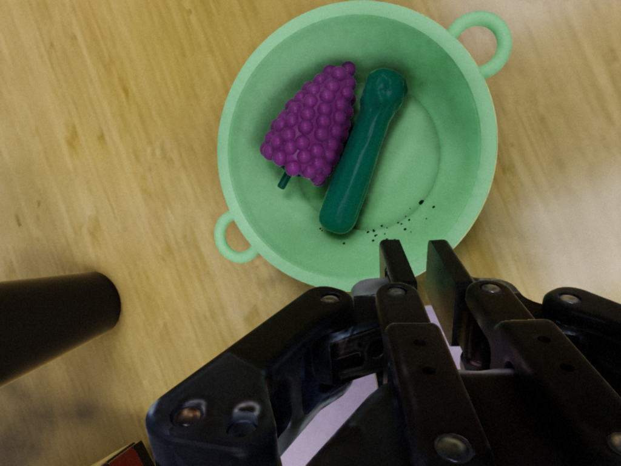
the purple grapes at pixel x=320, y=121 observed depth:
269 millimetres
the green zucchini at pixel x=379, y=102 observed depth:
263 millimetres
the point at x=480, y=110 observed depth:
221 millimetres
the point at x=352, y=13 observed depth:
237 millimetres
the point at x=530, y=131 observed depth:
265 millimetres
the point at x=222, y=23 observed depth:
324 millimetres
